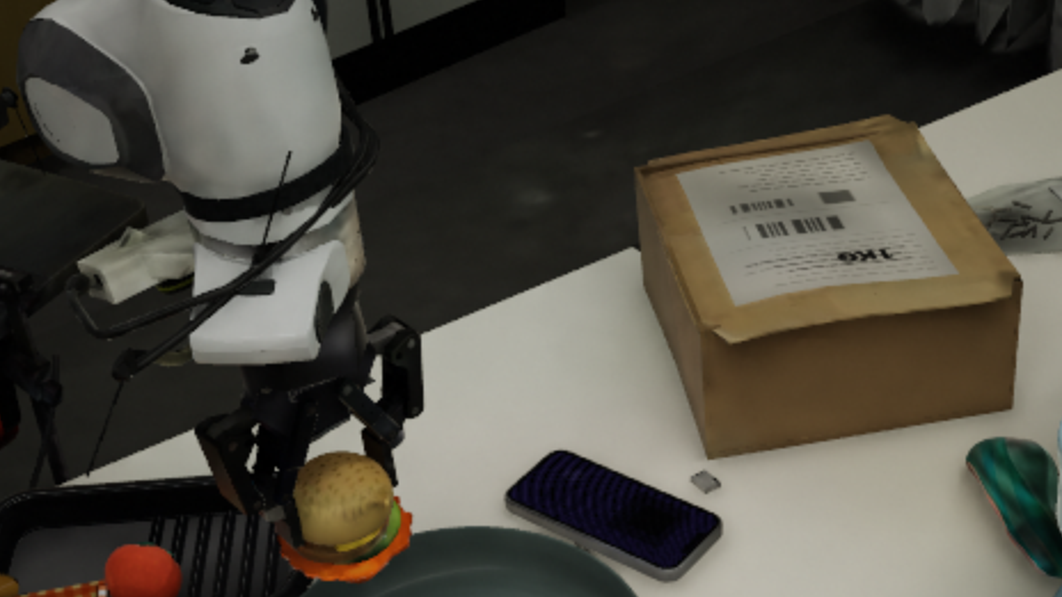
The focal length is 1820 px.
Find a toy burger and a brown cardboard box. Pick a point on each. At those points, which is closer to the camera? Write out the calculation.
Toy burger: at (337, 545), depth ≈ 106.1 cm
Brown cardboard box: at (822, 271), depth ≈ 130.2 cm
Depths: 106.1 < 130.2
Answer: toy burger
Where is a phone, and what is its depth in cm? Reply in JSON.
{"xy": [589, 511], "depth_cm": 128.7}
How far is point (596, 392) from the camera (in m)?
1.41
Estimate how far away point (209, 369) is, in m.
2.79
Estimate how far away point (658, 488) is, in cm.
132.0
